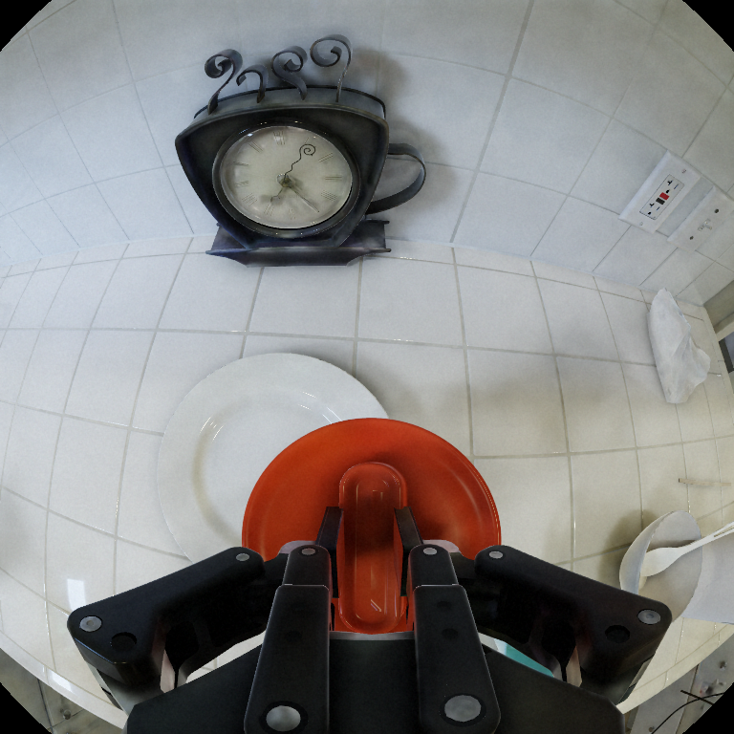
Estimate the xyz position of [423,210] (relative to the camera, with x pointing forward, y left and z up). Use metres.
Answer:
(0.342, -0.064, 0.175)

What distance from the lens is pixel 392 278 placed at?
0.360m

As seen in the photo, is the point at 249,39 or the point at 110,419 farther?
the point at 110,419

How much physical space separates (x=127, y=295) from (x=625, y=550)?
65.5cm

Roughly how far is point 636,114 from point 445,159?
209mm

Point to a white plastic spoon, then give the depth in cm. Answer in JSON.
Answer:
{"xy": [662, 557], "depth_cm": 22.2}

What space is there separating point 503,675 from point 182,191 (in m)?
0.441

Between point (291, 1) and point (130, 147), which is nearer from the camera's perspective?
point (291, 1)

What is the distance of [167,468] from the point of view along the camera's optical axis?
241 millimetres

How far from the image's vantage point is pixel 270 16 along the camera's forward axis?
14.5cm

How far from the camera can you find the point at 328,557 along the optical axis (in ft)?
0.275

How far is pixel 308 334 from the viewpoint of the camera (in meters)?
0.326

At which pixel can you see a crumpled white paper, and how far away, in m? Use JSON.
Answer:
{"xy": [678, 372], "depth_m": 0.308}

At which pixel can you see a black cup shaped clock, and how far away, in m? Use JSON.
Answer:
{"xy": [312, 176], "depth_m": 0.252}

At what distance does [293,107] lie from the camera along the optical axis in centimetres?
19.1

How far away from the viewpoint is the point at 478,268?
0.378m

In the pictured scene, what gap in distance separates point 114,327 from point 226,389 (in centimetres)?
19.2

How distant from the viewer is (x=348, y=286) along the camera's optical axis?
1.155 feet

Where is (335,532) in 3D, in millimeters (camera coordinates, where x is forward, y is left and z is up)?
(103, 11, -56)

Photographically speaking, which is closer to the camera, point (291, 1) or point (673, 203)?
point (291, 1)
